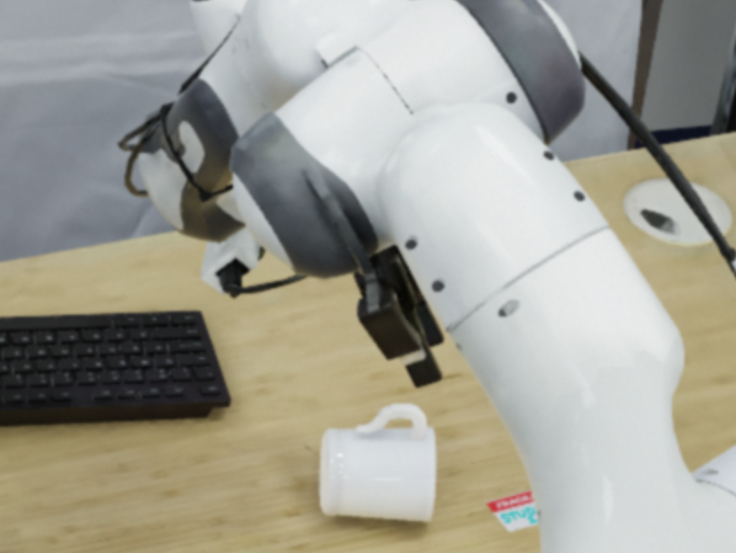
### camera-to-white mug at (x=402, y=477) minus camera-to-pixel (x=313, y=160)?
The white mug at (x=402, y=477) sits 2.3 ft further back.

### What's the z-distance of pixel (x=443, y=153) from the camera?
Its depth is about 7.0 ft.

### How far into the scene is pixel (x=128, y=368), counting from the camera?
It's about 10.0 ft away.

